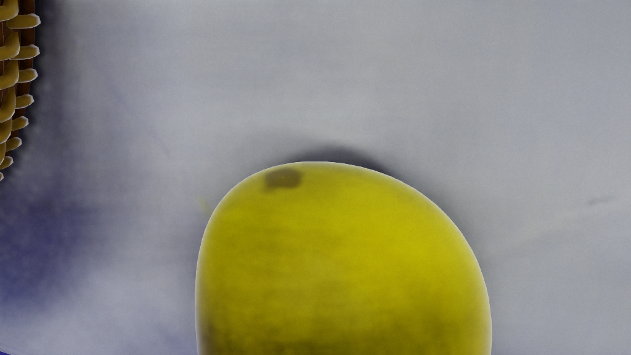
The point at 84,302 — depth? Answer: 15.3 centimetres.
The point at 272,189 — depth? Answer: 7.8 centimetres.
The point at 381,211 — depth? Answer: 7.6 centimetres.
The point at 381,102 — depth? Answer: 10.2 centimetres.
